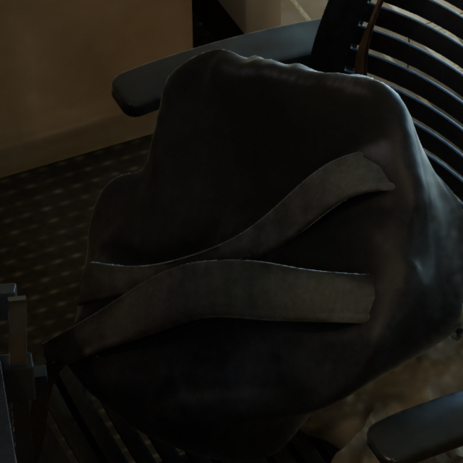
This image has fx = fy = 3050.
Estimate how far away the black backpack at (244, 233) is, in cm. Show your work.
True span ≈ 36.7 cm
Opposite edges: (236, 53), (256, 460)
Span in the image = √((256 - 236)² + (460 - 53)²) = 407 px
Distance = focal length · true span / span in the image = 3050 · 36.7 / 407 = 275.0 cm
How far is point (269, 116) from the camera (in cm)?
268.2
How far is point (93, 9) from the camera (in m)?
3.663
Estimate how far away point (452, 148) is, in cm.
285.7
